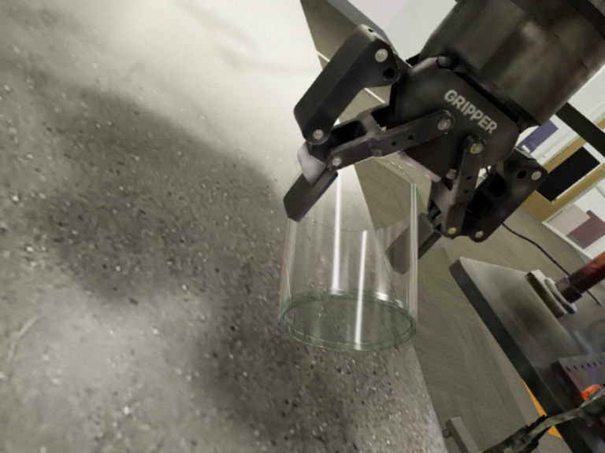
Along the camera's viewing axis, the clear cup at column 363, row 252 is 9.9in out.
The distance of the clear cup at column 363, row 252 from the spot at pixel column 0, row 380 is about 6.5in.
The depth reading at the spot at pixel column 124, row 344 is 9.5in.
